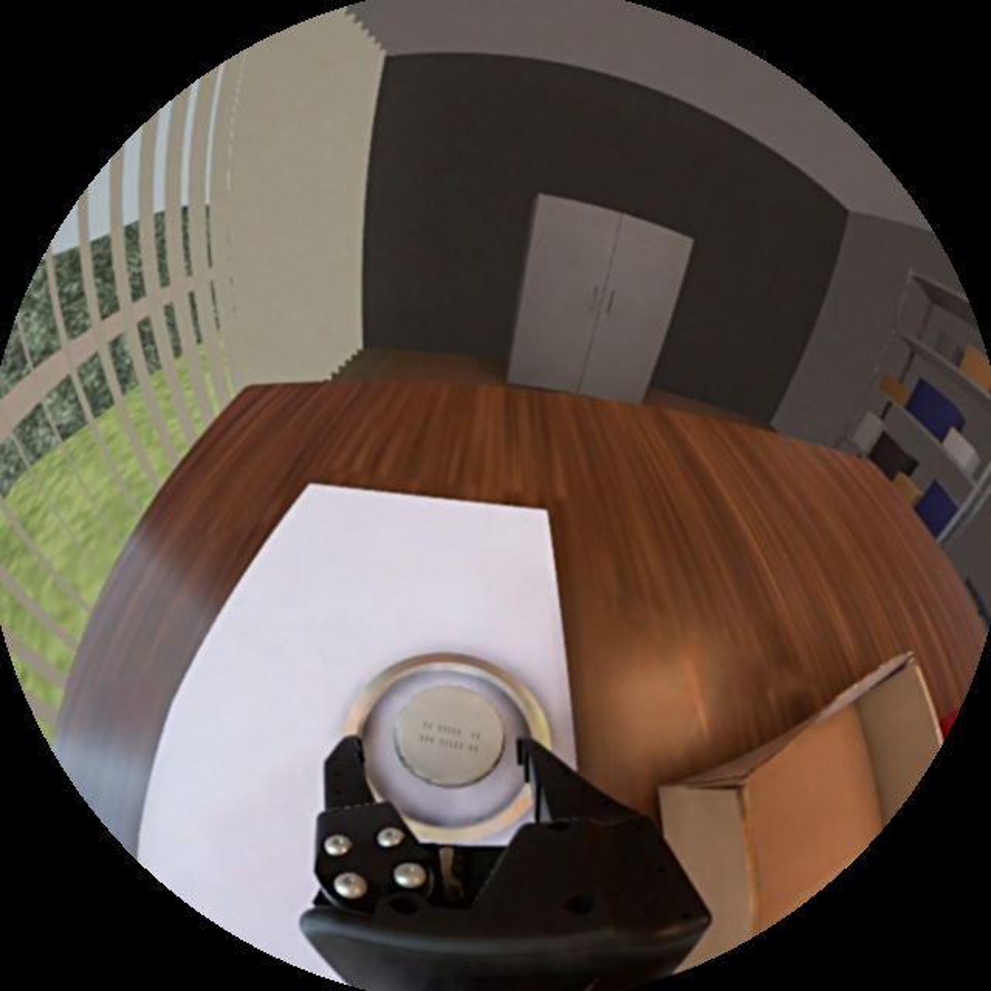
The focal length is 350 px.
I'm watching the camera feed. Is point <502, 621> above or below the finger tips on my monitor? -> In the image, point <502, 621> is above the finger tips.
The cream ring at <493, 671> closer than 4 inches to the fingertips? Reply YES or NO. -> YES
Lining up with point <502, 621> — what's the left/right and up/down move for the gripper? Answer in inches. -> 0.4 inches to the right and 1.3 inches up should do it.
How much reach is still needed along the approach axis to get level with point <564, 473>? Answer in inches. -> Looks like 6.8 inches.
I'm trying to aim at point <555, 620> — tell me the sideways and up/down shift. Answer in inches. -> Approximately 1.6 inches to the right and 1.3 inches up.
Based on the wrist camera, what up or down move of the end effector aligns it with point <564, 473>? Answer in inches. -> 5.4 inches up in the wrist view.
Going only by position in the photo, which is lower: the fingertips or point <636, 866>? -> In the photo, point <636, 866> appears lower than the fingertips.
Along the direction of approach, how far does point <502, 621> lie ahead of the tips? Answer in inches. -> Around 2.9 inches forward.
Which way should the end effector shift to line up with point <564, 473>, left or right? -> Right, no doubt.
